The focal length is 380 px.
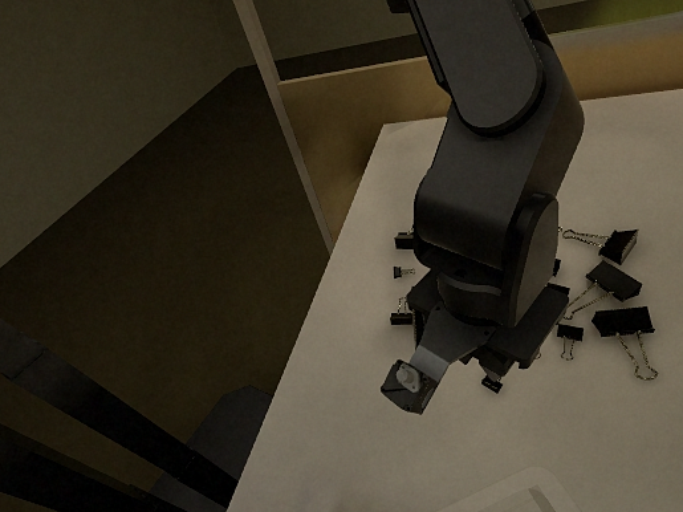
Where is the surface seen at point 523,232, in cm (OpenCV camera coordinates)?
(9.5, -1.2, 19.4)

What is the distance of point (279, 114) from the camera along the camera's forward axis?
1.004 meters

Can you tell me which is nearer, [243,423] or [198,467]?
[198,467]

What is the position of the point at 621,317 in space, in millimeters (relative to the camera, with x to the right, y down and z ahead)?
(307, 68, 400)

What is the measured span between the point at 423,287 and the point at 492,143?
13.4 cm

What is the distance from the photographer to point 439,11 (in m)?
0.215

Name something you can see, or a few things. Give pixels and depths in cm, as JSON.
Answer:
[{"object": "large black clip", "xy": [605, 322], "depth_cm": 40.2}]

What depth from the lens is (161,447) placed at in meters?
0.599

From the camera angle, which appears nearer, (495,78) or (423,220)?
(495,78)

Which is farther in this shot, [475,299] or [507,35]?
[475,299]

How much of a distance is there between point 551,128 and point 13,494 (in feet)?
2.112

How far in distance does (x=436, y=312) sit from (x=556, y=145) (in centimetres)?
13.5

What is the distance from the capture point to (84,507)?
51.2 cm

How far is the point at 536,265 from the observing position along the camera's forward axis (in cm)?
21.9

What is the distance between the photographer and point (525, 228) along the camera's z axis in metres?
0.193

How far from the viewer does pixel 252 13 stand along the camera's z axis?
2.835 ft

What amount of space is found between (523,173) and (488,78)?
5.0 centimetres

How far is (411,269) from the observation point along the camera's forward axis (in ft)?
1.827
